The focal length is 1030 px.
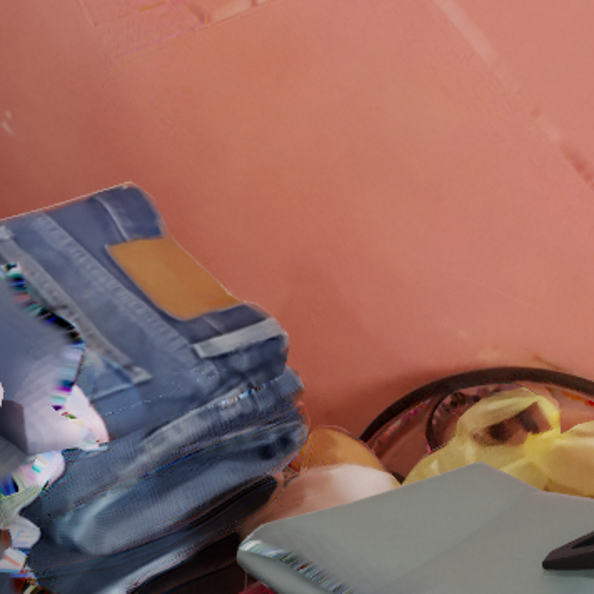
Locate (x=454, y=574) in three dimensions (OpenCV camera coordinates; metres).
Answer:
(0.081, 0.143, 0.525)

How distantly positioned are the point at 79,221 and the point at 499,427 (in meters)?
0.367

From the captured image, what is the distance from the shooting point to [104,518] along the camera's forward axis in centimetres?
54.8

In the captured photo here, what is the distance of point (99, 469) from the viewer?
1.785 feet

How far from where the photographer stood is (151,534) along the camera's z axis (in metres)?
0.579

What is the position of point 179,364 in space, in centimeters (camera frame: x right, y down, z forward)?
(-6.9, 4.0, 60.1)

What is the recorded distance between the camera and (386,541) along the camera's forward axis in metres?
0.584

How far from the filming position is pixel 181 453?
1.940 ft

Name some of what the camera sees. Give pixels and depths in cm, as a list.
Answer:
- folded grey shirt [483, 554]: 53.6 cm
- folded blue jeans [97, 289]: 63.9 cm

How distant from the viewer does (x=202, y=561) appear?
694mm

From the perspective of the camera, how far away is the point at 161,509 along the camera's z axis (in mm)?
577

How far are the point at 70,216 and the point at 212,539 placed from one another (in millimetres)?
240

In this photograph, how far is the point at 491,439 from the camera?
2.669 feet
